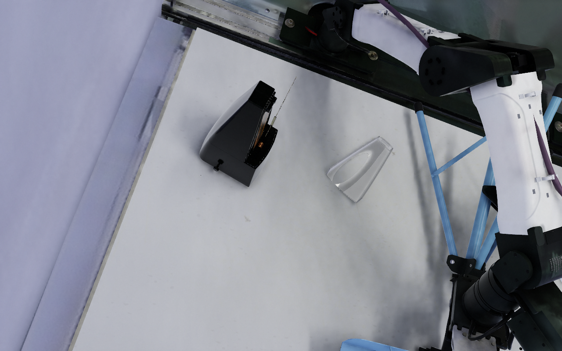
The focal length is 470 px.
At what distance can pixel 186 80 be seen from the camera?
811mm

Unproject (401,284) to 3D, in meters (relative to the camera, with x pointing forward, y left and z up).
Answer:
(0.799, -0.207, -0.187)

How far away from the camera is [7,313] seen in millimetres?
523

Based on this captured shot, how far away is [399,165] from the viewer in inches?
34.52

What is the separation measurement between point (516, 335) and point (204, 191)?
483 mm

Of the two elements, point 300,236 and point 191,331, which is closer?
point 191,331

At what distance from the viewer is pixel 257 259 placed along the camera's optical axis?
74.5cm

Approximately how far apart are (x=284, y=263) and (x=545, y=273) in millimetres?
374

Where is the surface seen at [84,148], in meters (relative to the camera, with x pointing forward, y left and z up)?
(0.629, 0.264, 0.037)

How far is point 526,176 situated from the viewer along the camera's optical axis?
1.698ft

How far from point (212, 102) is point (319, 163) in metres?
0.216

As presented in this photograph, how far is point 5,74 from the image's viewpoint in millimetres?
339

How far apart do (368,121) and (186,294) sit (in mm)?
458

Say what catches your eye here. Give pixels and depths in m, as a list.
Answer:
- light blue music stand [459,266]: 0.772 m
- black metronome [248,129]: 0.648 m
- clear metronome cover [359,179]: 0.841 m

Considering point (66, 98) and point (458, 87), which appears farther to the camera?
point (458, 87)

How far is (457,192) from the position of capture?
89.3 cm

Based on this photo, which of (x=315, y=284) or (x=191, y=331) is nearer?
(x=191, y=331)

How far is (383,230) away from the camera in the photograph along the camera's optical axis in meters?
0.823
